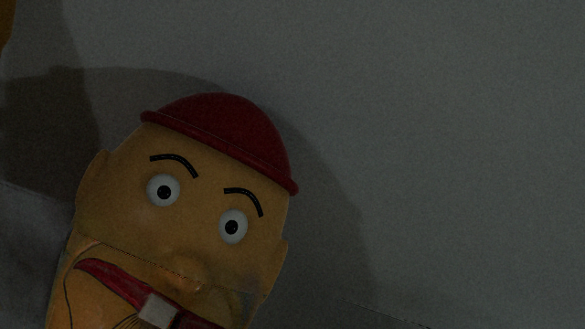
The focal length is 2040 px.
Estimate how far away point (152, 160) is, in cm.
158.5
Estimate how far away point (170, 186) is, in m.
1.57
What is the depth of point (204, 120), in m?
1.60
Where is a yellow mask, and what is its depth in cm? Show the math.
Pixel: (173, 180)
Endpoints: (76, 197), (287, 244)
Size in the image = sqrt((287 - 76)^2 + (244 - 197)^2) = 216 px
Actual size ≈ 17.4 cm
Distance from the camera = focal length * actual size / size in the image = 2040 * 17.4 / 216 = 164.3 cm
